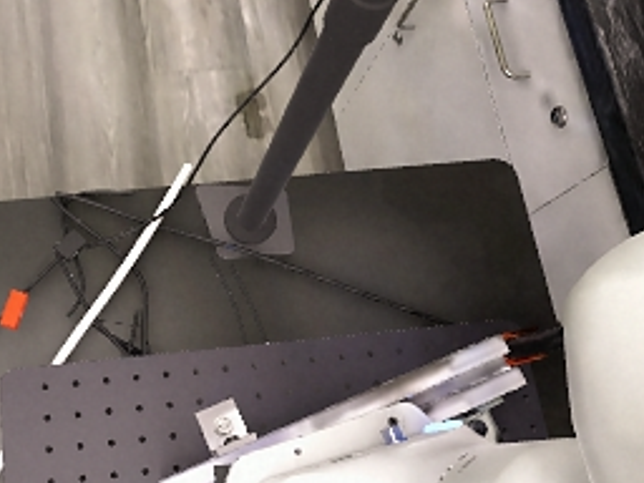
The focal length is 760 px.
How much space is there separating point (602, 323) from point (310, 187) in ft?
1.494

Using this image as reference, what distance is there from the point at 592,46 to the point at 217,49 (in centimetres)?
104.0

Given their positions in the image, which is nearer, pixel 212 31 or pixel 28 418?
pixel 28 418

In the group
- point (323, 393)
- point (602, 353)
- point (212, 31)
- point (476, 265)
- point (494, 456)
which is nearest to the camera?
point (602, 353)

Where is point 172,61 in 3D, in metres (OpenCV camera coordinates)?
(-0.338, -0.404, 1.665)

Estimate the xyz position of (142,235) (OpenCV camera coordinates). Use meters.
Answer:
(-0.160, -0.006, 0.654)

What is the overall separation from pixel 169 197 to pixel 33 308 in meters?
0.157

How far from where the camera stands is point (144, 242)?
2.140ft

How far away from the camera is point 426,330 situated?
0.695 m

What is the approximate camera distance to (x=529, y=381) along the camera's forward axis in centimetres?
70.5

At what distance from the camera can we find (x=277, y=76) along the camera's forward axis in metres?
1.720

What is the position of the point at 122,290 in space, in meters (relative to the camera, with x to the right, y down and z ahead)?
(-0.177, 0.043, 0.647)

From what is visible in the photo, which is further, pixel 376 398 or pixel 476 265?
pixel 476 265

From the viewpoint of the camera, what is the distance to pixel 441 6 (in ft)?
3.680

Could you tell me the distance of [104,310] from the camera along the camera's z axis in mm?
638

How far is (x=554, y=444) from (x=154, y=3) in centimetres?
152.7

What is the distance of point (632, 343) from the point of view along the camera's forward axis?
0.275 metres

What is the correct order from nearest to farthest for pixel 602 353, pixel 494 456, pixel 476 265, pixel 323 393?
pixel 602 353 < pixel 494 456 < pixel 323 393 < pixel 476 265

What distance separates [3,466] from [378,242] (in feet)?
1.258

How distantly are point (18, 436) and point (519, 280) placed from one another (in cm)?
46.7

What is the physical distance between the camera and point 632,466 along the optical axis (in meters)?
0.271

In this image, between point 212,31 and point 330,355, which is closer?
point 330,355

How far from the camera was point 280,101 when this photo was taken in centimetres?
170.2
